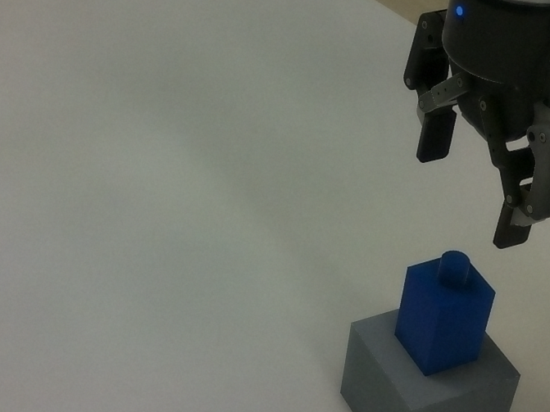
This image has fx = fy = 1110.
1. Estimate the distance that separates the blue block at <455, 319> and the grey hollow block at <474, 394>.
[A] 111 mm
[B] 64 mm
[B] 64 mm
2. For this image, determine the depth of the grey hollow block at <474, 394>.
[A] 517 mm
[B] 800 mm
[B] 800 mm
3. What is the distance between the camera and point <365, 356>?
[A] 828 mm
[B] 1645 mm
[A] 828 mm
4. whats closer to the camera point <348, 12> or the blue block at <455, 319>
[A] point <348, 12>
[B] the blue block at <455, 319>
[B] the blue block at <455, 319>
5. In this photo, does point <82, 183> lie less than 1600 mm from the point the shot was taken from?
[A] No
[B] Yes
[B] Yes
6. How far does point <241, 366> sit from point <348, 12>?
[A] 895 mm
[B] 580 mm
[B] 580 mm
